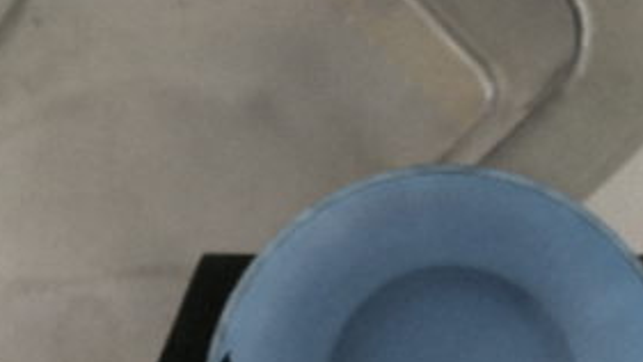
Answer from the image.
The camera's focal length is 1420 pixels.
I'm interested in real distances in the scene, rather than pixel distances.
| Euclidean the point at [284, 127]–the point at [138, 161] | 31 millimeters |
| the point at [364, 1] distance from lens | 301 millimeters |
| farther from lens, the point at [138, 161] or the point at [575, 33] | the point at [138, 161] |
| distant one of the point at [113, 150], the point at [408, 191] | the point at [113, 150] |
| direct distance the point at [575, 33]–the point at [287, 76] | 86 millimeters |
